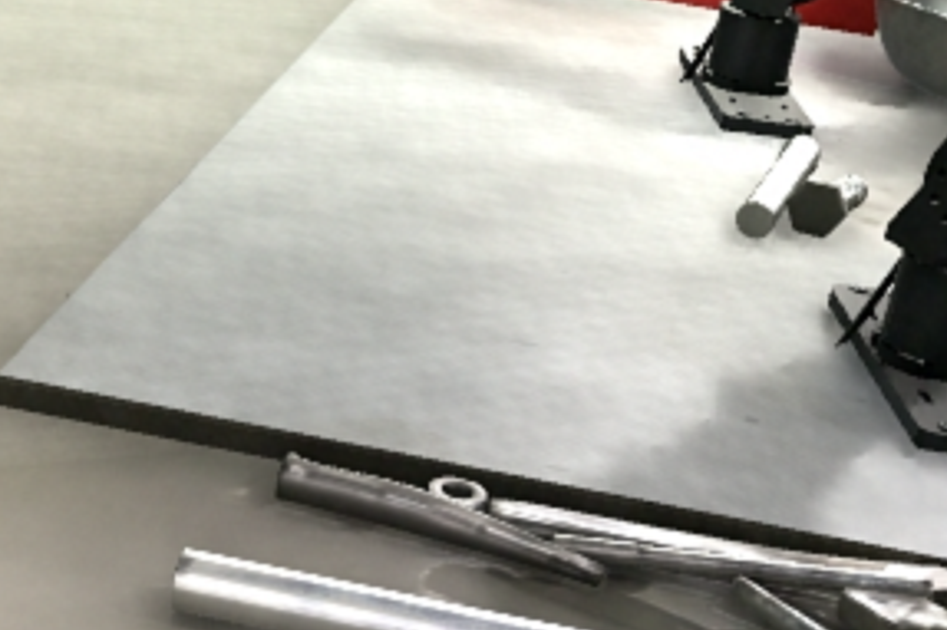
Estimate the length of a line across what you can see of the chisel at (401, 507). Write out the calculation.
Real span ≈ 14.6 cm
Edge pixels: (277, 474), (596, 561)
Span in the image = √((596 - 277)² + (561 - 474)²) = 331 px
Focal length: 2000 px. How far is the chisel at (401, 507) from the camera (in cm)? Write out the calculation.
Distance = focal length × real span / span in the image = 2000 × 14.6 / 331 = 88.2 cm
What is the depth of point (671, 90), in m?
1.57
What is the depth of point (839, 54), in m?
1.75
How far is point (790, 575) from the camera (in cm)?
87.2
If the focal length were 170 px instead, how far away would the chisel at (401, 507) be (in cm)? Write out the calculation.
Distance = focal length × real span / span in the image = 170 × 14.6 / 331 = 7.5 cm
